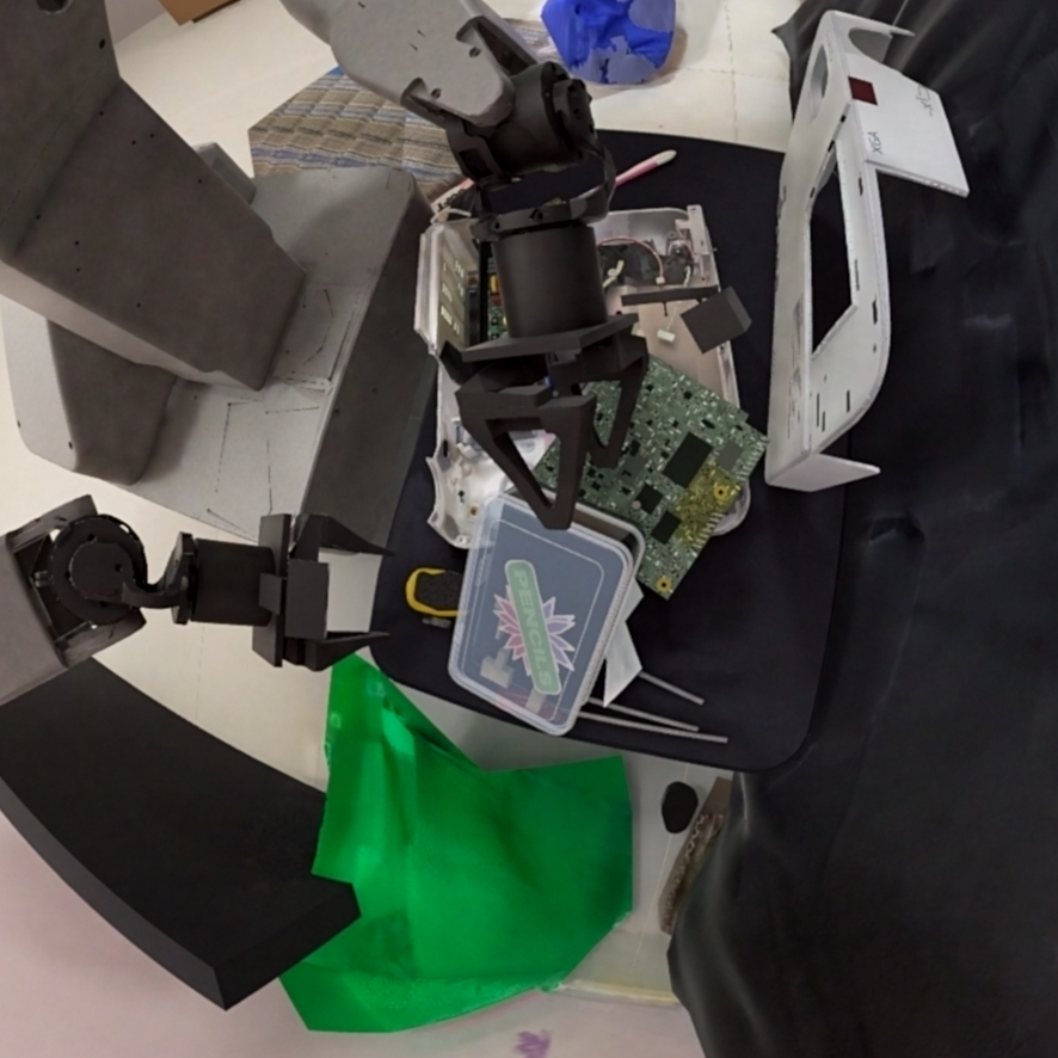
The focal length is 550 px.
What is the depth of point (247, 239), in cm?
49.1
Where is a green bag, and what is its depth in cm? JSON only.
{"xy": [448, 877], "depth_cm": 54.0}
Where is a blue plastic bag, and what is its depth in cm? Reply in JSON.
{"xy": [610, 1], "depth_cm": 73.6}
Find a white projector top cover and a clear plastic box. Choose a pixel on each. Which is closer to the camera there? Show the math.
White projector top cover: at (903, 112), depth ≈ 21.6 cm
Clear plastic box: at (528, 650), depth ≈ 36.6 cm
Comparison: 21.6 < 36.6
Closer: white projector top cover
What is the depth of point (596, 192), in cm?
25.3
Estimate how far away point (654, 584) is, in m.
0.376
